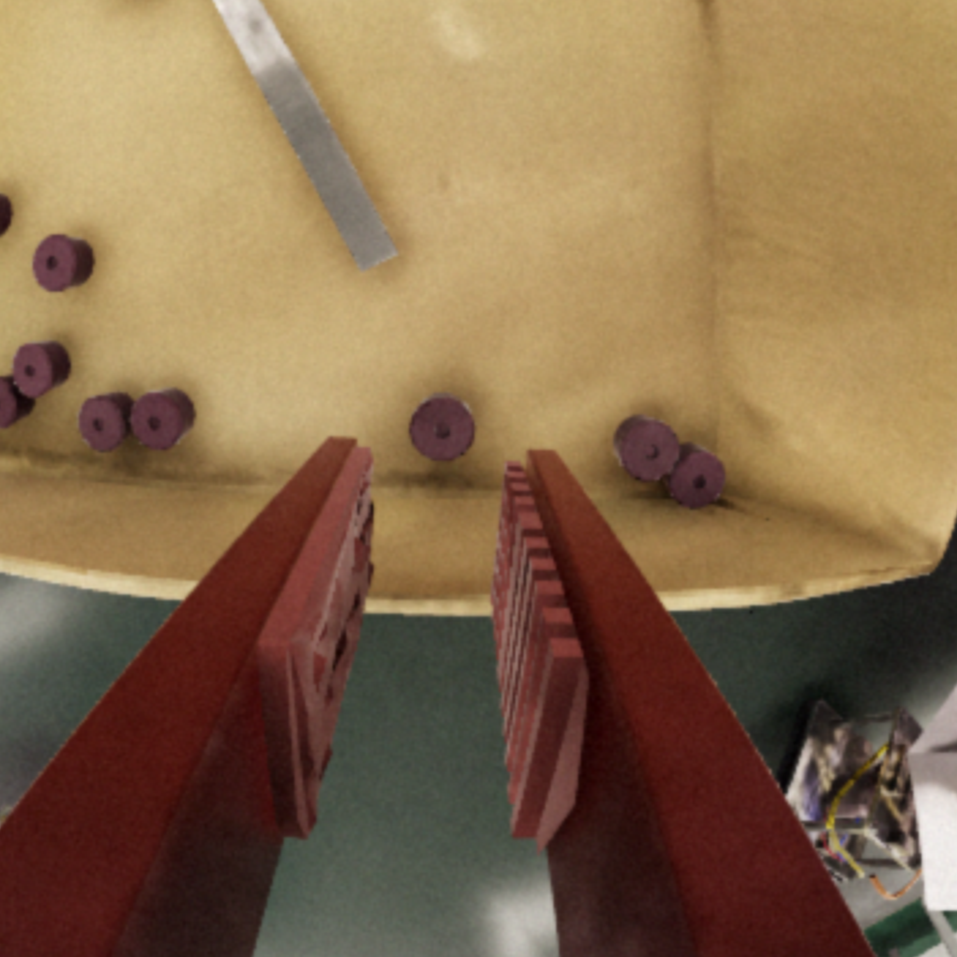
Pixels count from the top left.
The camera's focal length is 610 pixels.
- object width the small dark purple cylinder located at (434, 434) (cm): 1.3
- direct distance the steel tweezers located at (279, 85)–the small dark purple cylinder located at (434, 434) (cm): 7.9
